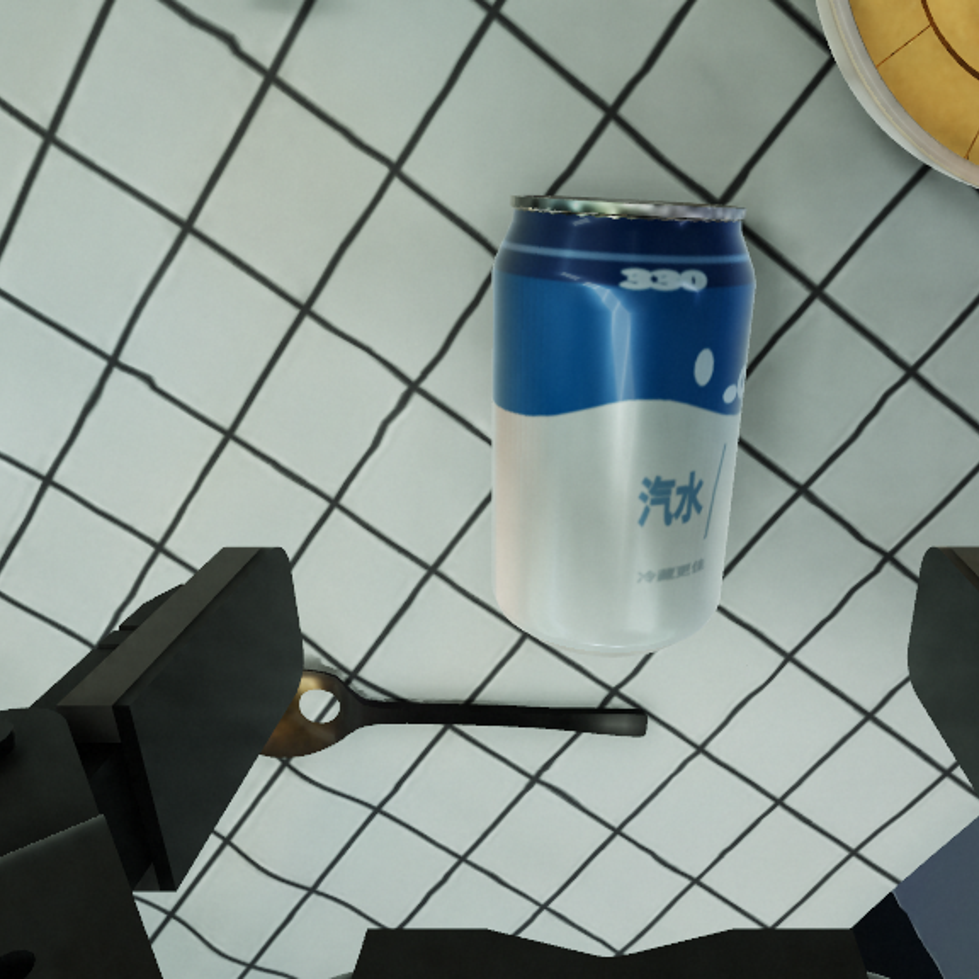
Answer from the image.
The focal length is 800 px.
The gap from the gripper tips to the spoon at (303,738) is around 20.1cm.
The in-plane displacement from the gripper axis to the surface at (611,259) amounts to 0.1cm right and 4.0cm up.
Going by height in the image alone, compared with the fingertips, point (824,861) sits lower.
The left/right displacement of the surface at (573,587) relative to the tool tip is 0.7cm left.
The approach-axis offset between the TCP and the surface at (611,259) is 6.6cm.
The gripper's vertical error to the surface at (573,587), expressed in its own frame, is 3.4cm down.
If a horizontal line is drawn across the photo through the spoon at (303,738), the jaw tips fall above it.
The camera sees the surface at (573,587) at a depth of 18.8cm.
